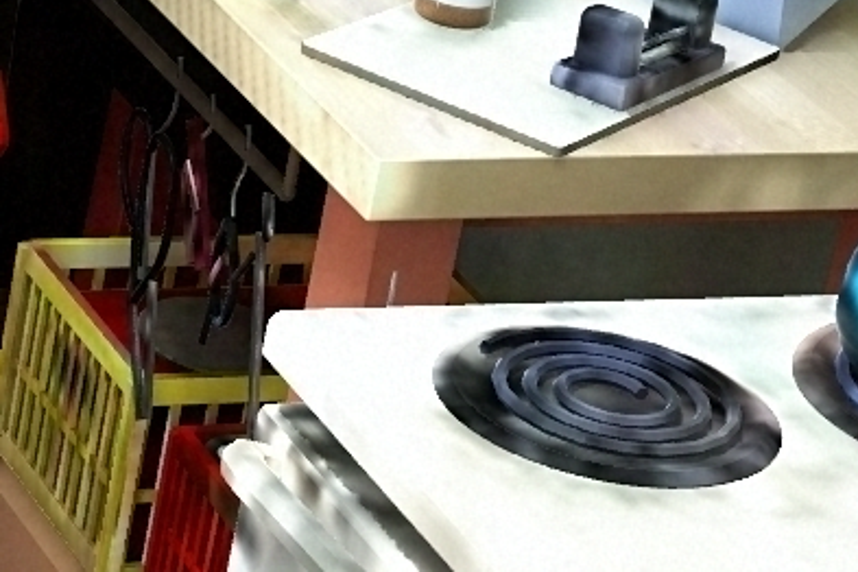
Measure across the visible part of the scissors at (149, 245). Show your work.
Actual size ≈ 21.3 cm
Opposite edges: (149, 116), (149, 418)
Size in pixels = 418 - 116 = 302 px
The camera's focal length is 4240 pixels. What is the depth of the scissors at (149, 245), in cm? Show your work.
Depth = focal length · actual size / size in pixels = 4240 · 21.3 / 302 = 299.0 cm
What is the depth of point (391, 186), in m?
2.595
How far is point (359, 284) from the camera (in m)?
2.717
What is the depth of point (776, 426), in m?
2.314
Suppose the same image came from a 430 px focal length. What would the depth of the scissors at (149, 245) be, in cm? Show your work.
Depth = focal length · actual size / size in pixels = 430 · 21.3 / 302 = 30.3 cm
